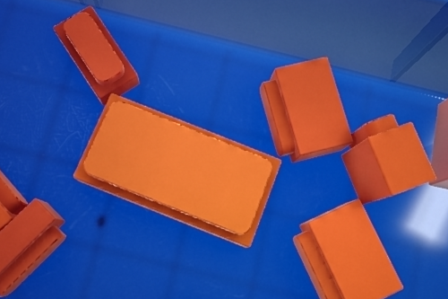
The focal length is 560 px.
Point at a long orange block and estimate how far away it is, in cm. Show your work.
Position in the image: (196, 184)
Edge pixels: (91, 135), (265, 204)
Size in pixels = √((265 - 91)² + (204 - 135)²) = 187 px
True size ≈ 6.2 cm
Depth = focal length · true size / size in pixels = 560 · 6.2 / 187 = 18.6 cm
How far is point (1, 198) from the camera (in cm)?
17.9
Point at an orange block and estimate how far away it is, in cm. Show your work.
Position in the image: (330, 254)
Edge pixels: (310, 277), (380, 242)
Size in pixels = √((380 - 310)² + (277 - 242)²) = 78 px
True size ≈ 2.6 cm
Depth = focal length · true size / size in pixels = 560 · 2.6 / 78 = 18.7 cm
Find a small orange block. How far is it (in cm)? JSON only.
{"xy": [3, 251], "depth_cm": 17.3}
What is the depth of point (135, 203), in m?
0.191
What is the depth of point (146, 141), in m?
0.185
